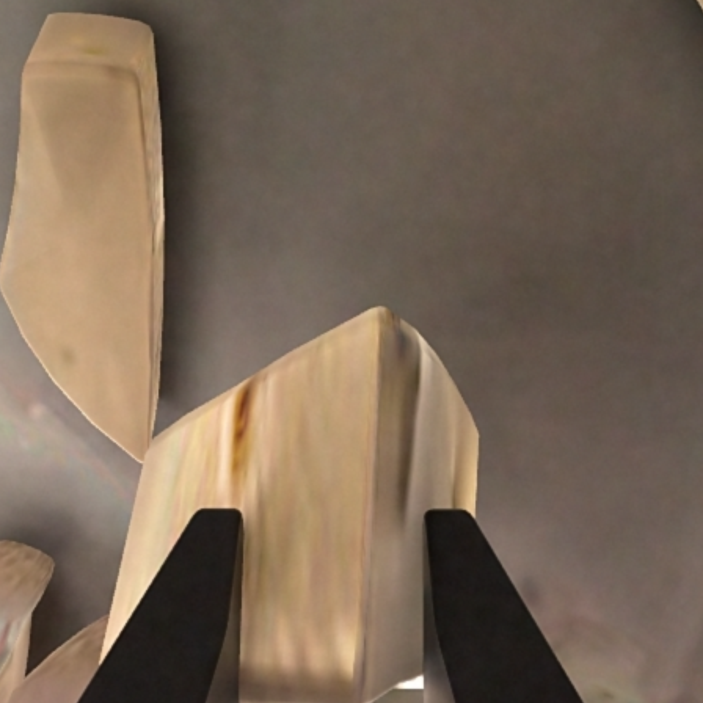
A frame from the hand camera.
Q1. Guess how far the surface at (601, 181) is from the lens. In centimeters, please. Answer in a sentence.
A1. The z-distance from the camera to the surface at (601, 181) is 16.0 cm.

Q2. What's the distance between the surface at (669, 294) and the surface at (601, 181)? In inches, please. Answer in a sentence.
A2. The surface at (669, 294) and the surface at (601, 181) are 0.7 in apart.

